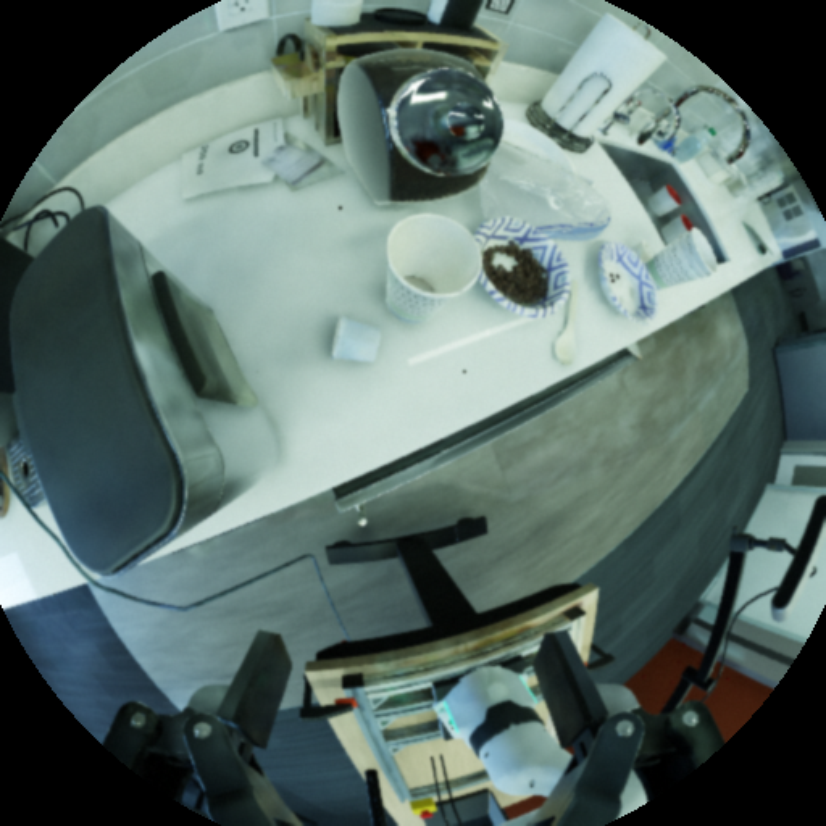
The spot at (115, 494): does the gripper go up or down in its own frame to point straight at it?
In the gripper's own frame, the vertical direction toward the spot at (115, 494) is up.
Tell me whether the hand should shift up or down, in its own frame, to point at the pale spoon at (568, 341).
For pointing at the pale spoon at (568, 341), the required vertical shift in gripper coordinates is up.
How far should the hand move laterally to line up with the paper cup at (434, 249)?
For the paper cup at (434, 249): 2 centimeters to the right.
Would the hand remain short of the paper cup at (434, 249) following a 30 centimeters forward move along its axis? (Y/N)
N
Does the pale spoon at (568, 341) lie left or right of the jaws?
Should be right.
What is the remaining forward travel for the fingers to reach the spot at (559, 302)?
Estimated 30 centimeters.
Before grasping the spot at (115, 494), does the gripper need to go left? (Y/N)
Y
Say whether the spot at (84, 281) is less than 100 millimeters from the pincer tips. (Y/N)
N
